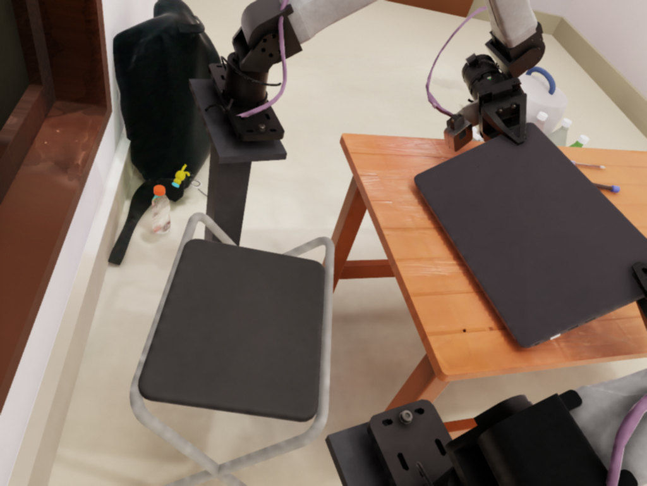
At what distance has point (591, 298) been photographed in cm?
58.6

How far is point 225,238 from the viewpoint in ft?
2.682

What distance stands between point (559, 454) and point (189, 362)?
0.419 metres

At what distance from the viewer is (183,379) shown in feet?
1.863

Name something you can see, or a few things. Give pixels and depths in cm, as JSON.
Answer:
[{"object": "black laptop", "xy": [579, 266], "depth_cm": 61.1}, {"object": "folding stool", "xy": [197, 345], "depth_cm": 60.1}, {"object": "plastic bottle", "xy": [159, 218], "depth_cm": 112.9}]

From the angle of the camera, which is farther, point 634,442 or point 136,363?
point 136,363

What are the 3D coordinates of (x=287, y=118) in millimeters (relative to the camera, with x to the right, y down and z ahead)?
(-123, -421, 1642)

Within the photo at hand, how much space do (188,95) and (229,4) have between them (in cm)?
122.0

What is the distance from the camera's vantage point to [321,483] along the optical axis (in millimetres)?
865

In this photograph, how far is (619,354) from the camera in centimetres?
63.1

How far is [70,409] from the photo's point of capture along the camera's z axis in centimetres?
85.4

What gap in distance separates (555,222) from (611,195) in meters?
0.339

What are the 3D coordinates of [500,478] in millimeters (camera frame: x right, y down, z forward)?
(118, 156, 322)

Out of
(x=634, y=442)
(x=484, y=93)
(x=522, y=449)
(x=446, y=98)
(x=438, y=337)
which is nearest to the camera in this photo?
(x=634, y=442)

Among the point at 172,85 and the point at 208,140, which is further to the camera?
the point at 208,140

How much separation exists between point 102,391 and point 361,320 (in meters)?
0.558

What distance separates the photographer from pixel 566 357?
606 mm

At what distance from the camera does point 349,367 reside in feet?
3.411
